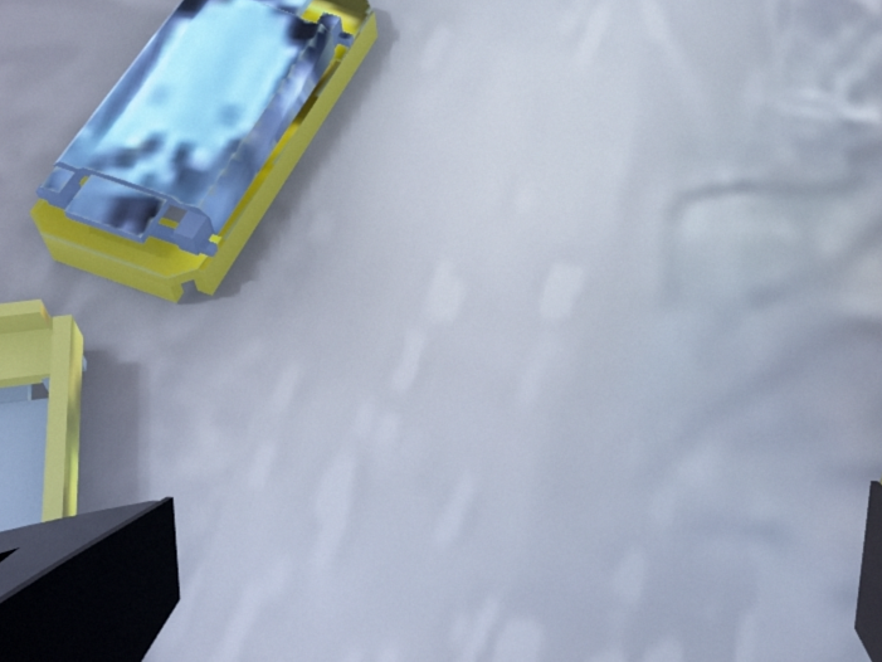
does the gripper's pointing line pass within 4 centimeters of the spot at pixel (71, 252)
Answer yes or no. no
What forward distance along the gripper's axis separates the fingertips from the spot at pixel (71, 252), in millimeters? about 71 millimeters
